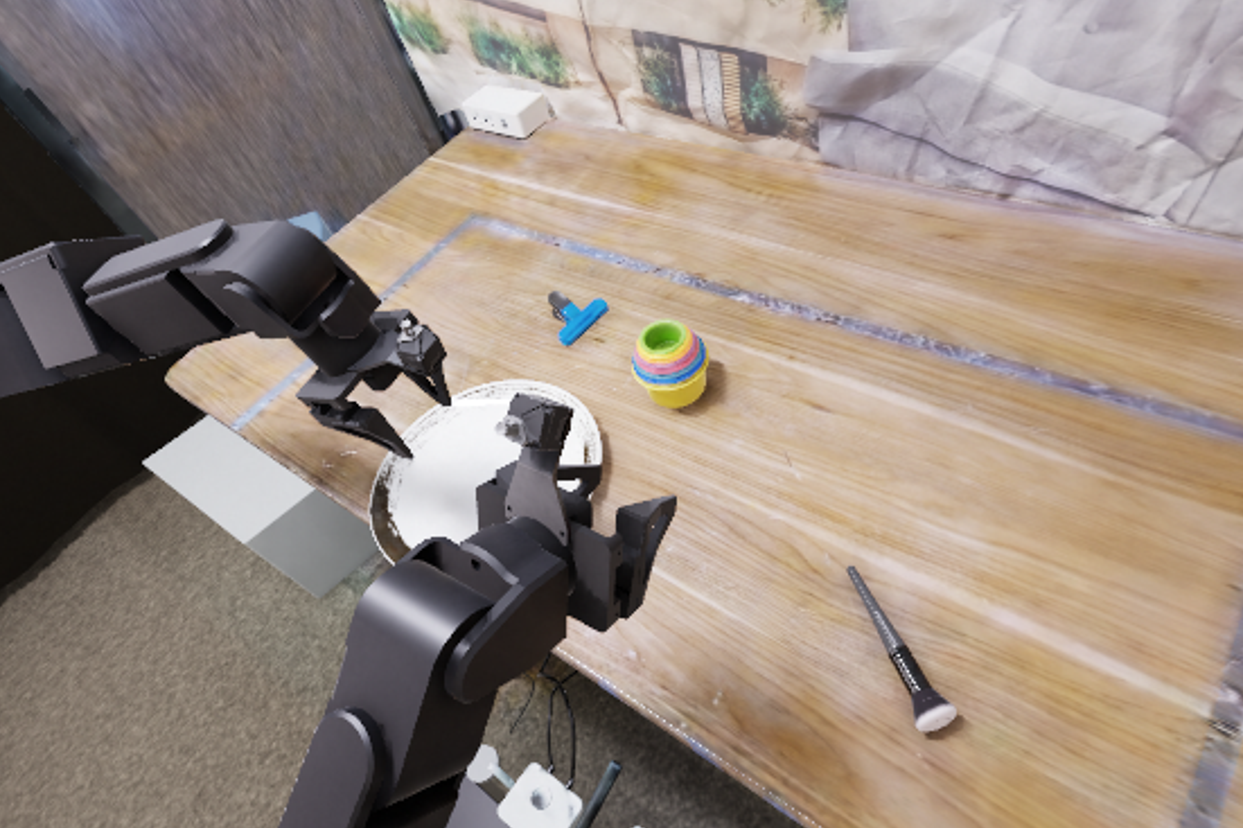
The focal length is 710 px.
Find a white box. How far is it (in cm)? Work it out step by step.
Position in the image: (497, 104)
Edge pixels: (462, 105), (548, 119)
Apparent size = √((548 - 462)² + (119 - 105)²) = 87 px
Real size ≈ 15.5 cm
Depth = focal length × real size / apparent size = 710 × 15.5 / 87 = 126.5 cm
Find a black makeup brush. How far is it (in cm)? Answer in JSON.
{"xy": [937, 705], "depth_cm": 52.2}
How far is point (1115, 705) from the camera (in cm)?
52.3
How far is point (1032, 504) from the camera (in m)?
0.63
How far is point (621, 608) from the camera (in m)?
0.42
